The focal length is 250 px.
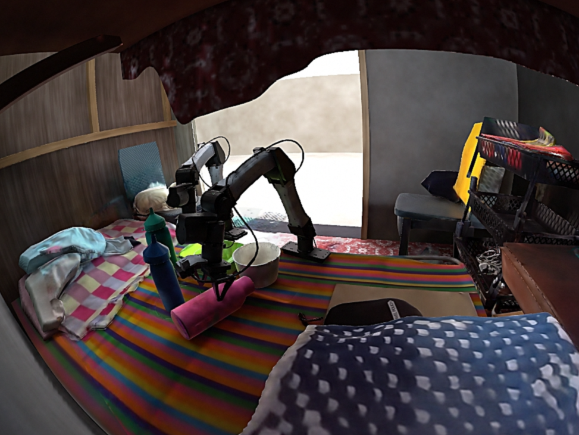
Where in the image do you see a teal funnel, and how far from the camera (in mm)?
(153, 222), 791 mm

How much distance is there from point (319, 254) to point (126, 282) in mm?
779

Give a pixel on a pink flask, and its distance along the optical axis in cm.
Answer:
[204, 316], 60.7 cm

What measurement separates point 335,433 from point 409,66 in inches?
68.63

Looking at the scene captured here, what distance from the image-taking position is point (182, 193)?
32.02 inches

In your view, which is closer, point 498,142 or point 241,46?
point 241,46

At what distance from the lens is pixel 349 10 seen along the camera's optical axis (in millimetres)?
184

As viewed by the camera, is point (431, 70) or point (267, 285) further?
point (431, 70)

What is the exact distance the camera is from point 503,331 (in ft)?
0.792

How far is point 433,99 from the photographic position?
4.255 ft

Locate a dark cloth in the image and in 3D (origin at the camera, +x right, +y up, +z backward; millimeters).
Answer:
(443, 182), at (890, 200, -1261)

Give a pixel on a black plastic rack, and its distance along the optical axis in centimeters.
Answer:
(532, 223), 66.4 centimeters

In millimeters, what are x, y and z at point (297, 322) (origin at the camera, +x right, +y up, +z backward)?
(23, -294, -665)

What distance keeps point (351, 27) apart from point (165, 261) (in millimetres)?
694

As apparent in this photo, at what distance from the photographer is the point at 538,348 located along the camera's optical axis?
0.591 ft

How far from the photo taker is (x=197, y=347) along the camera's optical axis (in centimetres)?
58.3

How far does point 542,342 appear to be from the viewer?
185 millimetres

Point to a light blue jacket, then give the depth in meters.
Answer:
[46,250], 0.654 meters

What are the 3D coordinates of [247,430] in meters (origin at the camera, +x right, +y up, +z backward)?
(-0.044, -0.227, -0.199)

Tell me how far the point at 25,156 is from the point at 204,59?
49.57 inches

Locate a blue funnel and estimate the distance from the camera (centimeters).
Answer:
[149,254], 63.0 centimeters

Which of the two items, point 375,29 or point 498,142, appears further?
point 498,142

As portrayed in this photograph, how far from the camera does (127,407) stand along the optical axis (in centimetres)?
38.6
